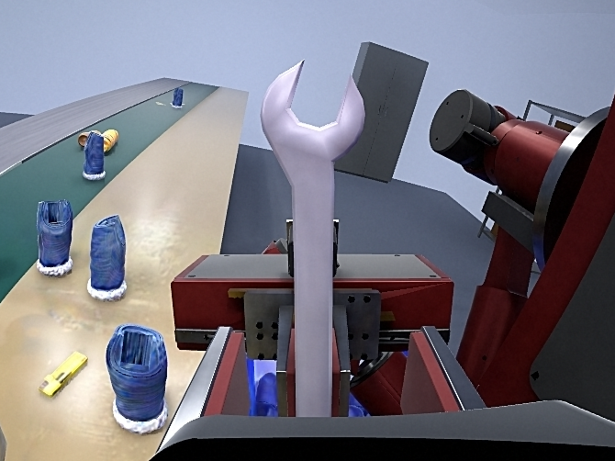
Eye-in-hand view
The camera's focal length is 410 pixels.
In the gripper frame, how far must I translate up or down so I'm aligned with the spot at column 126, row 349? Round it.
down 17 centimetres
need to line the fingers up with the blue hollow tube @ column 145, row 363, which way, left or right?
left
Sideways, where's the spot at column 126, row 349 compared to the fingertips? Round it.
left 21 centimetres
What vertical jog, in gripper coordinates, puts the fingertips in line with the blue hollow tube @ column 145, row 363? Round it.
down 19 centimetres
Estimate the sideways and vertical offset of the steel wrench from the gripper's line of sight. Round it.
left 0 centimetres / up 5 centimetres
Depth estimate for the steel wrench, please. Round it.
roughly 11 centimetres
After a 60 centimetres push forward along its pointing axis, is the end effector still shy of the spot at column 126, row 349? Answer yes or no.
no
